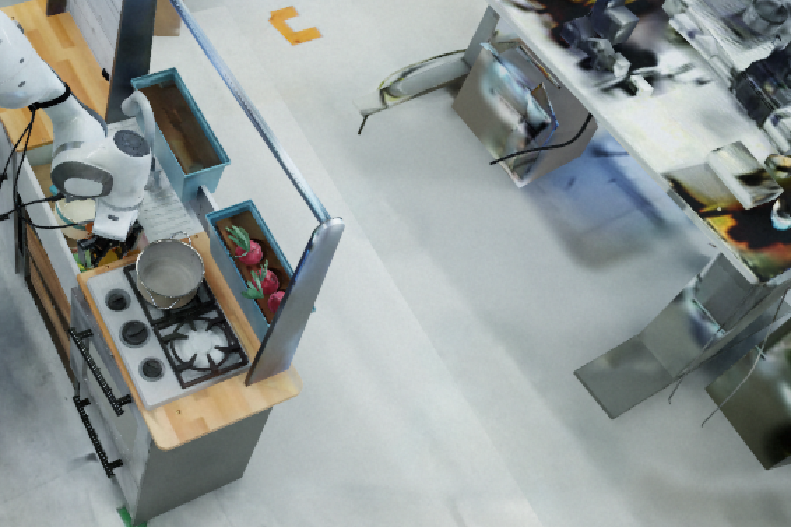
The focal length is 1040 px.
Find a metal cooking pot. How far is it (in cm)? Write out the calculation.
Position in the image: (162, 278)
Edge pixels: (138, 288), (201, 257)
Size in pixels = sqrt((201 - 138)^2 + (288 - 257)^2) = 70 px
True size ≈ 13.1 cm
Distance = focal length * true size / size in pixels = 1040 * 13.1 / 70 = 194.6 cm
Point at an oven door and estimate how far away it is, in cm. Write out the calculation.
Position in the image: (106, 375)
Edge pixels: (69, 317), (145, 468)
Size in pixels = sqrt((145 - 69)^2 + (468 - 317)^2) = 169 px
True size ≈ 33.8 cm
Distance = focal length * true size / size in pixels = 1040 * 33.8 / 169 = 208.0 cm
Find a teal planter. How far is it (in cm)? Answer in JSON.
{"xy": [176, 126], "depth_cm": 208.5}
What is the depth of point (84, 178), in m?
1.85
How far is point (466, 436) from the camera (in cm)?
260.8
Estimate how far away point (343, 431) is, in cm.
255.9
